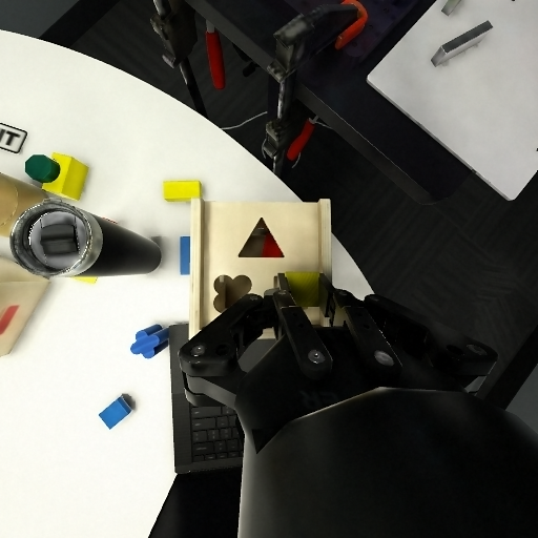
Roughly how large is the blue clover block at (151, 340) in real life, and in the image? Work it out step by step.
Physical size ~ 5.1 cm
Edge pixels: (135, 335), (167, 346)
Size in pixels = sqrt((167 - 135)**2 + (346 - 335)**2) = 34 px
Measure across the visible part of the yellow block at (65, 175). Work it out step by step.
Physical size ~ 6.4 cm
Edge pixels: (60, 196), (71, 156)
Size in pixels = sqrt((71 - 60)**2 + (196 - 156)**2) = 41 px
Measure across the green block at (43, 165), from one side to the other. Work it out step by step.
Physical size ~ 4.0 cm
Edge pixels: (36, 180), (48, 156)
Size in pixels = sqrt((48 - 36)**2 + (180 - 156)**2) = 27 px
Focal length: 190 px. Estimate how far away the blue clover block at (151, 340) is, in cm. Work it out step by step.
Depth = focal length * physical size / size in pixels = 190 * 5.1 / 34 = 28.5 cm
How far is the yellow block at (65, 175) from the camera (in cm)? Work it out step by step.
Depth = focal length * physical size / size in pixels = 190 * 6.4 / 41 = 29.7 cm
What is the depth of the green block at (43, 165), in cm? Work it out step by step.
Depth = focal length * physical size / size in pixels = 190 * 4.0 / 27 = 28.1 cm
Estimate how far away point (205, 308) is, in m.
0.191
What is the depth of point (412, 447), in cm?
3.0
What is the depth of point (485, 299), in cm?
106.8
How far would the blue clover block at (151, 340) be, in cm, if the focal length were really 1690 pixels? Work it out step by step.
Depth = focal length * physical size / size in pixels = 1690 * 5.1 / 34 = 253.5 cm
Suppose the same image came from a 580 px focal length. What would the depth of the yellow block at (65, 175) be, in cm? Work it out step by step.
Depth = focal length * physical size / size in pixels = 580 * 6.4 / 41 = 90.5 cm
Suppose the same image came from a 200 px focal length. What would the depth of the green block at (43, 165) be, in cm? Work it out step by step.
Depth = focal length * physical size / size in pixels = 200 * 4.0 / 27 = 29.6 cm
